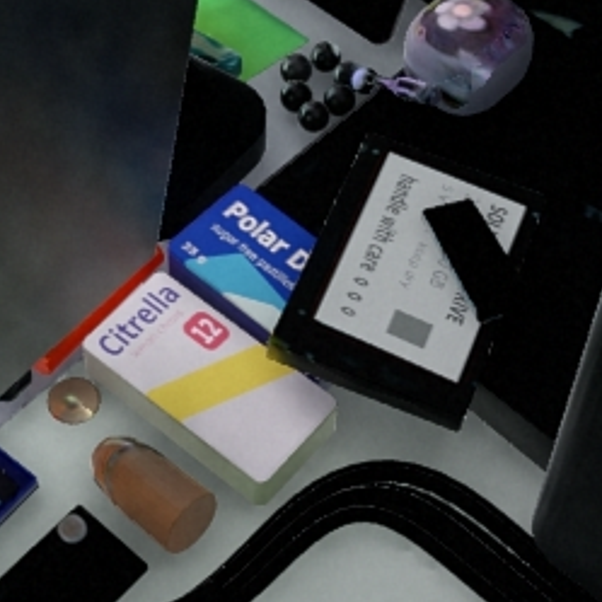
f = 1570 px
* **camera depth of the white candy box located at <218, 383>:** 55.5 centimetres.
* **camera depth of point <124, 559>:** 53.6 centimetres.
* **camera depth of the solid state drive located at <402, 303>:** 54.6 centimetres.
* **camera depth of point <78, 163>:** 41.0 centimetres.
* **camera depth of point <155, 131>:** 44.2 centimetres.
